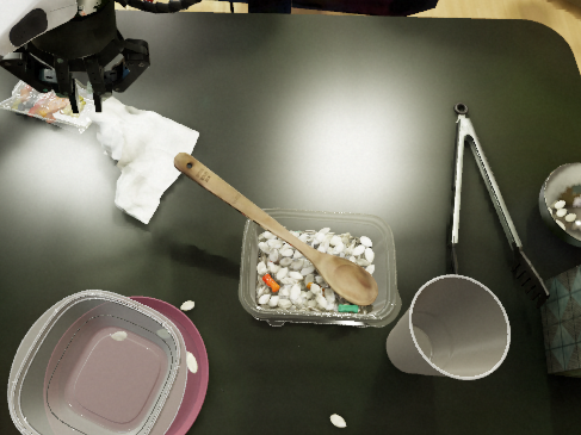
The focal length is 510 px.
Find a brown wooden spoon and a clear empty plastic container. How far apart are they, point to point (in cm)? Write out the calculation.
Brown wooden spoon: pixel (340, 275), depth ≈ 63.6 cm
Clear empty plastic container: pixel (112, 330), depth ≈ 62.1 cm
Gap across the image ≈ 28.7 cm
Depth gap = 63.6 - 62.1 = 1.5 cm
Total distance = √(gap across the image² + depth gap²) = √(28.7² + 1.5²) = 28.7 cm
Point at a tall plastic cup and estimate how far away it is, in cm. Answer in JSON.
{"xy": [427, 334], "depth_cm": 64.8}
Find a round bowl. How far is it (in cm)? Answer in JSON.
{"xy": [570, 181], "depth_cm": 73.6}
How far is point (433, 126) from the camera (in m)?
0.791
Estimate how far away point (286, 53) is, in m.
0.834
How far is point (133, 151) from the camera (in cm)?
70.1
